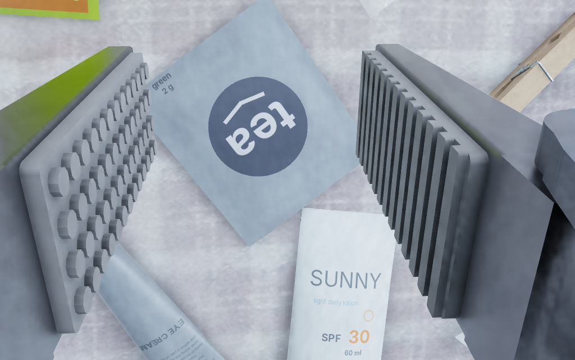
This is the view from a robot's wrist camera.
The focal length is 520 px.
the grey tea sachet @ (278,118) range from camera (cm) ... 20
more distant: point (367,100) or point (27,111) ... point (367,100)
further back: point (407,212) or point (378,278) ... point (378,278)
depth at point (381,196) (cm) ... 9
